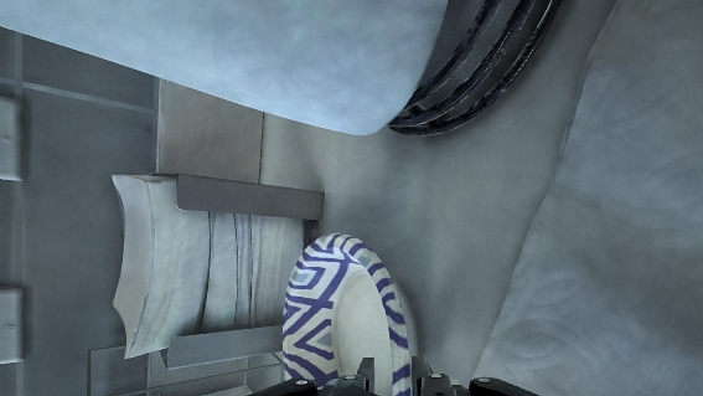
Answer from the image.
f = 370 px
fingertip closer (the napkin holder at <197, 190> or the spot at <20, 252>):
napkin holder at <197, 190>
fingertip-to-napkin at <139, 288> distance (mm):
233
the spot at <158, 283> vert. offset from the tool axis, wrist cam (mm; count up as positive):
45
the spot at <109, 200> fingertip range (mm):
352
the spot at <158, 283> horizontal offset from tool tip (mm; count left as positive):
164
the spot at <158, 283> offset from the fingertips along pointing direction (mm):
60
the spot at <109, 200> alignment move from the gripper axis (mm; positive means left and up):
284, 120
